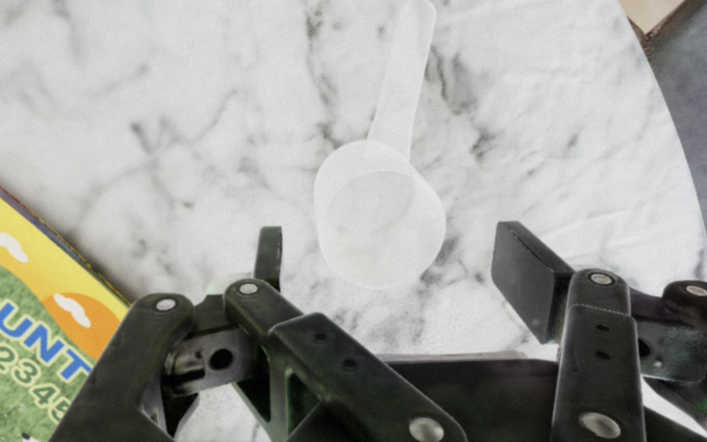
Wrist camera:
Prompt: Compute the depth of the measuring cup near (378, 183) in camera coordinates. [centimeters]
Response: Roughly 23.1 cm.

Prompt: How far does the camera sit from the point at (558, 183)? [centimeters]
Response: I'd estimate 24.2 cm.

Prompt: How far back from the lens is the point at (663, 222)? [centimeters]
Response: It's roughly 25.6 cm from the lens.

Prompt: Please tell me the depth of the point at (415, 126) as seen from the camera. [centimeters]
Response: I'd say 22.4 cm.

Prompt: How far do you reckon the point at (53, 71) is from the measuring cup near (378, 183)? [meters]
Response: Just about 0.144 m.

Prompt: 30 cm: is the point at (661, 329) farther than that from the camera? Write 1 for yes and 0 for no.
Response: 0

